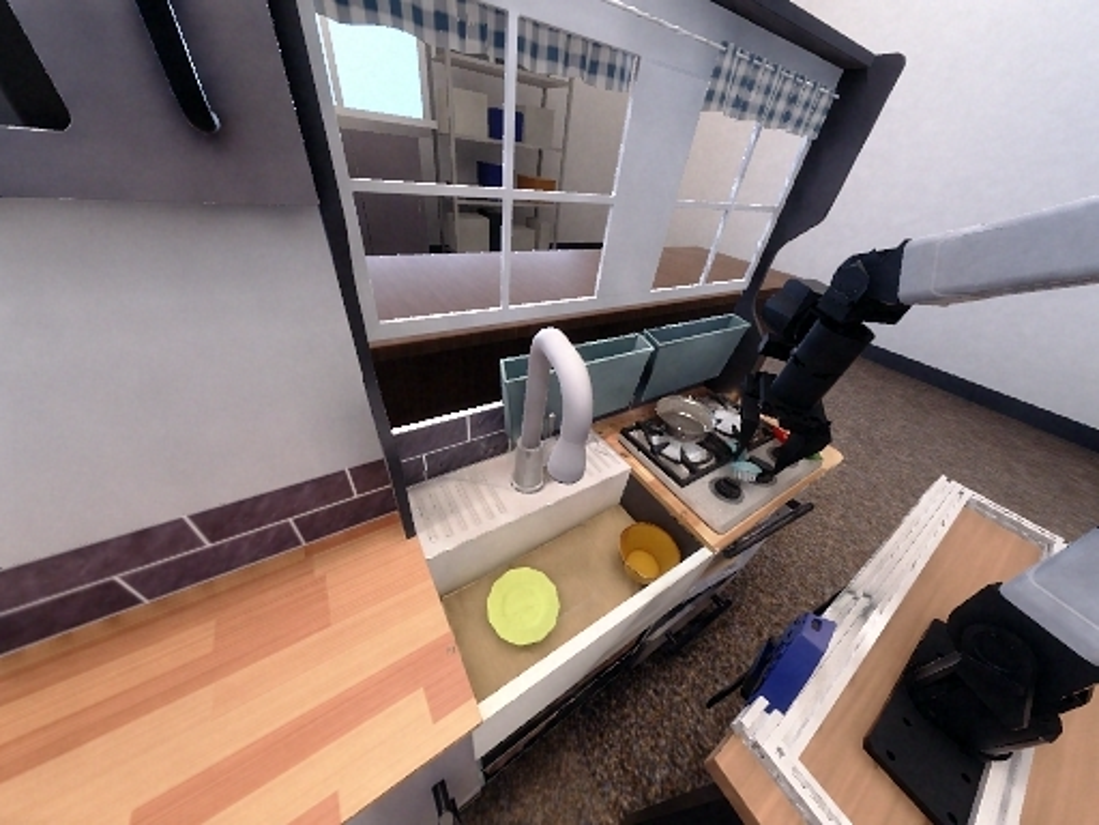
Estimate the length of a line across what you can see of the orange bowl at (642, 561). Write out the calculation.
Real size ≈ 7.9 cm
Edge pixels: (623, 562), (671, 538)
Apparent size = sqrt((671 - 623)^2 + (562 - 538)^2) = 54 px
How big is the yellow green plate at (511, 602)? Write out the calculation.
Real size ≈ 9.3 cm
Edge pixels: (487, 605), (560, 605)
Apparent size = 560 - 487 = 73 px
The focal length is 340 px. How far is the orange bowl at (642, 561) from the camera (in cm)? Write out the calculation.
Distance from the camera = focal length * real size / apparent size = 340 * 7.9 / 54 = 49.7 cm
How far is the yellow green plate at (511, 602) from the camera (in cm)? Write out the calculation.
Distance from the camera = focal length * real size / apparent size = 340 * 9.3 / 73 = 43.3 cm
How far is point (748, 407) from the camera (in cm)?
47.0
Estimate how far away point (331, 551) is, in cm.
38.7
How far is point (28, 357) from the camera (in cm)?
20.4
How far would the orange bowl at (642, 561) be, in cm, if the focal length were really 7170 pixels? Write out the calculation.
Distance from the camera = focal length * real size / apparent size = 7170 * 7.9 / 54 = 1048.9 cm
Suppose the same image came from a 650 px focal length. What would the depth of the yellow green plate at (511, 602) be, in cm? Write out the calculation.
Distance from the camera = focal length * real size / apparent size = 650 * 9.3 / 73 = 82.8 cm
